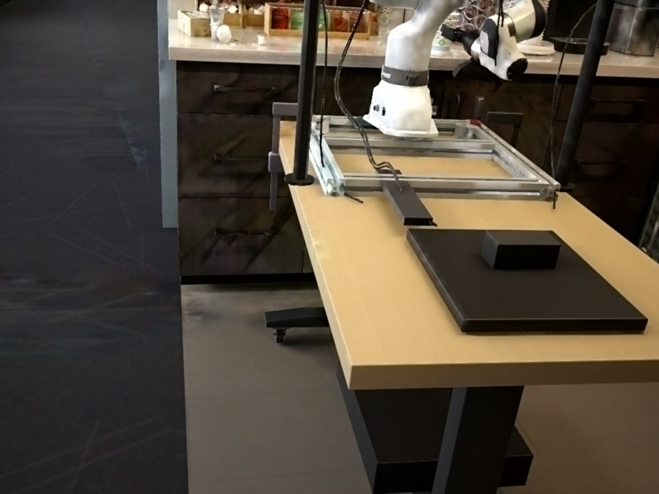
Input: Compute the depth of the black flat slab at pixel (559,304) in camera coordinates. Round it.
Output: About 1.0 meters.
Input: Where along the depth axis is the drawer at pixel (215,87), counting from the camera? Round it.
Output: It's about 2.0 meters away.
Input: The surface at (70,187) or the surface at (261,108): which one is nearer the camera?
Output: the surface at (261,108)
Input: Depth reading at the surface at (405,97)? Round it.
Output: The surface at (405,97) sits about 1.6 meters away.
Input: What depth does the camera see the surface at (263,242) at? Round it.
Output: Roughly 2.3 meters.
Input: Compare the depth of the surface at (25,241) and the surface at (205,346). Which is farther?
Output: The surface at (25,241) is more distant.
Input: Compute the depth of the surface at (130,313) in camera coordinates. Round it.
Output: I'd say 2.2 meters.
